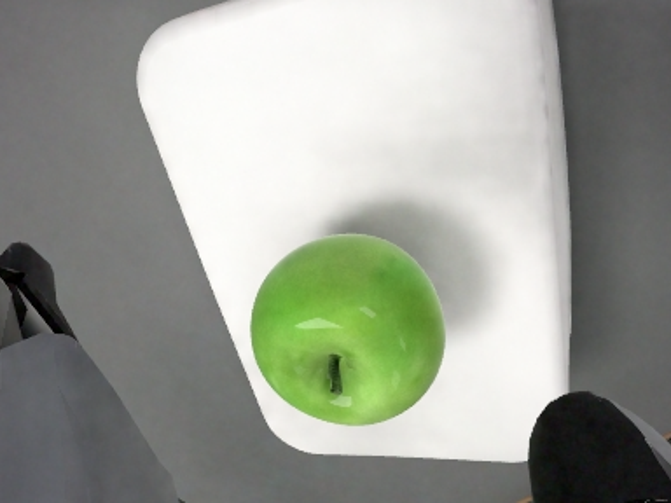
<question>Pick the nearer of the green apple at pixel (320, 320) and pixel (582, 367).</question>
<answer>The green apple at pixel (320, 320)</answer>
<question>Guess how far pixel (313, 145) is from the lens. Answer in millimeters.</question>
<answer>232 millimeters</answer>
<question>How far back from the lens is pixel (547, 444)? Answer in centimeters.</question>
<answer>10.2 centimeters</answer>
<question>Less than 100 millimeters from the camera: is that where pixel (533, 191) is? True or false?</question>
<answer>False</answer>
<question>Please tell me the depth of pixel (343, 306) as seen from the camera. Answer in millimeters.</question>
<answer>186 millimeters</answer>
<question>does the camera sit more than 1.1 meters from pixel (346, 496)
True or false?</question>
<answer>False</answer>
